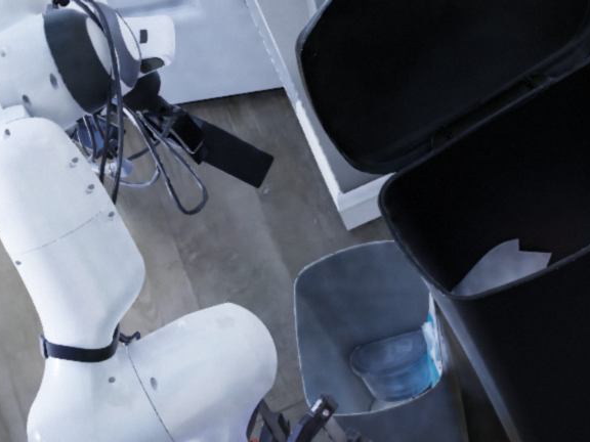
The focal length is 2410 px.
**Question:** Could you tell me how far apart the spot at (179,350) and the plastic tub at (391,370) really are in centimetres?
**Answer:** 119 centimetres

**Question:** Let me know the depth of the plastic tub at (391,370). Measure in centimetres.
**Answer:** 346 centimetres

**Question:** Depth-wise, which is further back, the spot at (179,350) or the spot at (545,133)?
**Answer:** the spot at (545,133)

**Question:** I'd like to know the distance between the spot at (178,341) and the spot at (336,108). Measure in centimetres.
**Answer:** 83 centimetres

